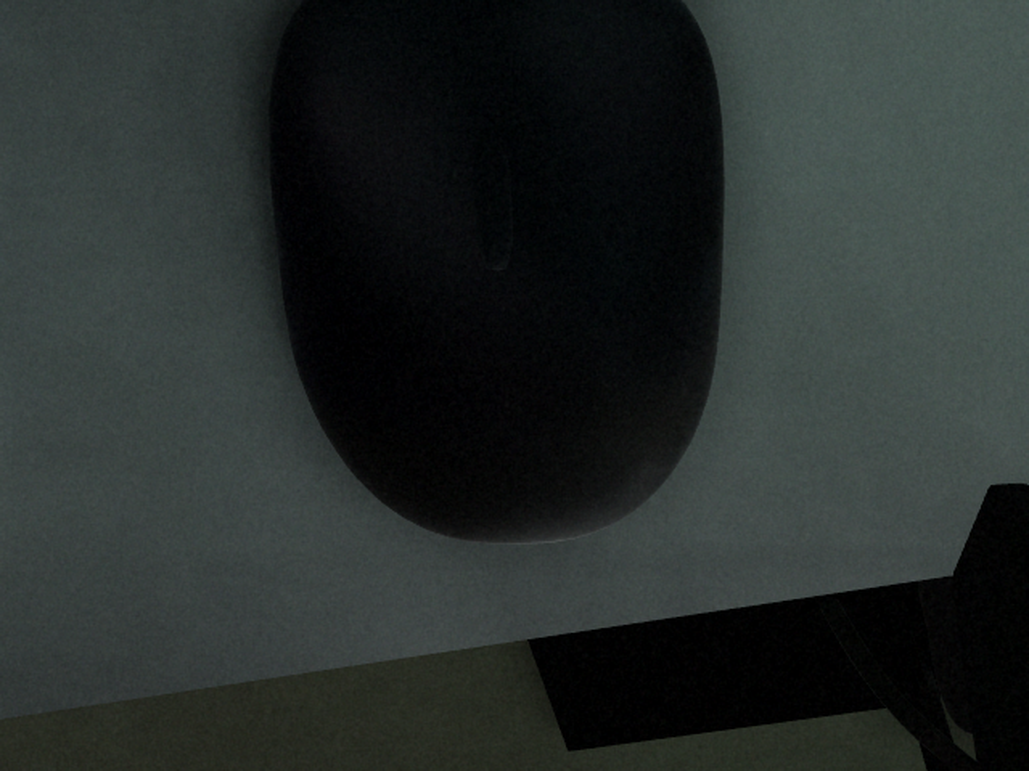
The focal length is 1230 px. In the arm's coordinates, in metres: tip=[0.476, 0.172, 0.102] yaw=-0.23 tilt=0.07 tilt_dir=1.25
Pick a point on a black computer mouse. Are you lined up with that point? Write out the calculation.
Black computer mouse: pixel (526, 188)
Going straight down, the gripper lands at: (462, 104)
Offset right in the image ≈ 0.009 m
Offset up in the image ≈ -0.011 m
Image right, in the arm's axes = (cos(yaw), sin(yaw)) = (cos(-0.23), sin(-0.23)) = (0.974, -0.228)
Image up, in the arm's axes = (-sin(yaw), cos(yaw)) = (0.228, 0.974)
Move = offset right × image right + offset up × image up = 0.009 × (0.974, -0.228) + (-0.011) × (0.228, 0.974) = (0.006, -0.013) m
New position = tip + move = (0.476, 0.172) + (0.006, -0.013) = (0.482, 0.159) m
Length of the move = √(0.006² + (-0.013)²) = 0.014 m
Lined up (within 0.02 m)? 0.014 < 0.02, so yes
